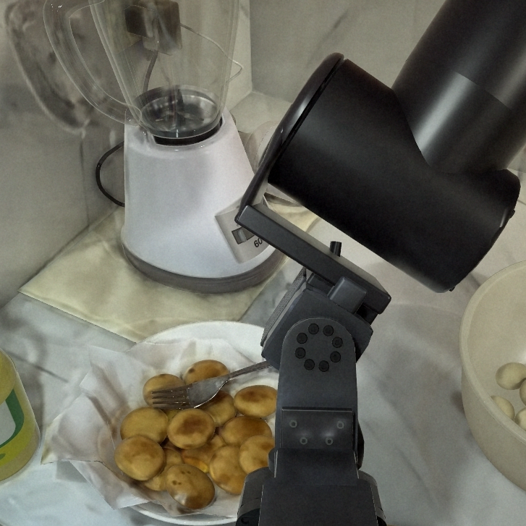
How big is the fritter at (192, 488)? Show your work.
Real size ≈ 4.5 cm
Edges: (170, 467), (208, 504)
Apparent size = √((208 - 170)² + (504 - 467)²) = 53 px
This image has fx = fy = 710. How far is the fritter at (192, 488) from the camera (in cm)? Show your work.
Depth = focal length · real size / apparent size = 710 · 4.5 / 53 = 60.3 cm
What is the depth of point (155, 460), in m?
0.592
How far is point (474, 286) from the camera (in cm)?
80.8
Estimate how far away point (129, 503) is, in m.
0.524
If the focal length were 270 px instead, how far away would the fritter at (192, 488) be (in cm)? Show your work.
Depth = focal length · real size / apparent size = 270 · 4.5 / 53 = 22.9 cm
